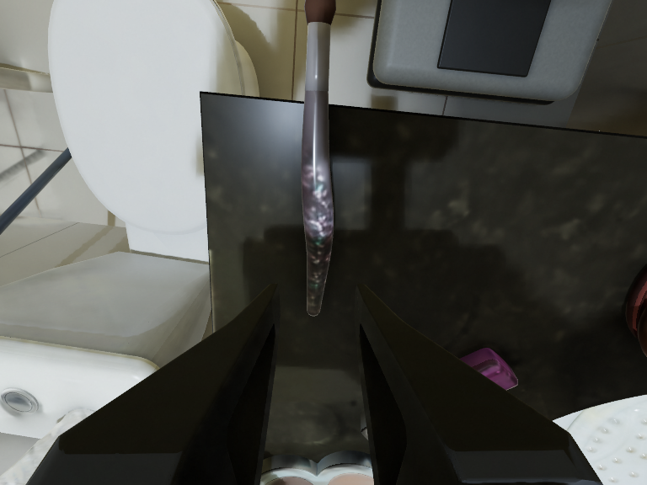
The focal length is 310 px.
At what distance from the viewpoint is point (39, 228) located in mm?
1060

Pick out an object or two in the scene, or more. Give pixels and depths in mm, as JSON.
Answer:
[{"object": "makeup brush", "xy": [315, 135], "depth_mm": 106}]

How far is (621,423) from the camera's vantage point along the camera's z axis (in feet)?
0.757

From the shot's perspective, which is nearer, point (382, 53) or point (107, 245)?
point (382, 53)

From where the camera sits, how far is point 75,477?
0.038 m

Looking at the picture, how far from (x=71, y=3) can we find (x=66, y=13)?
1.7 cm

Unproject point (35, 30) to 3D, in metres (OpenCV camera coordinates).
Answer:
(-0.824, -0.607, 0.901)

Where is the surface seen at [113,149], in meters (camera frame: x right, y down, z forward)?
(-0.401, -0.178, 0.600)

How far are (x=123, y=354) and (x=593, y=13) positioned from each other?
1.038 metres

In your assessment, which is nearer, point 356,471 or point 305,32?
point 356,471

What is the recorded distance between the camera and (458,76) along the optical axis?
70.9 centimetres

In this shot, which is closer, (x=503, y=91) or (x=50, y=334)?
(x=50, y=334)

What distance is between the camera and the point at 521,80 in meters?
0.704

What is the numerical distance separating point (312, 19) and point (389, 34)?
28.34 inches

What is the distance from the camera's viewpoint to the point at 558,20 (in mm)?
656

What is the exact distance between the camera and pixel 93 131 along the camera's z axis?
590mm

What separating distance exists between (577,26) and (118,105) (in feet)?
3.046

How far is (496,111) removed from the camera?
35.88 inches
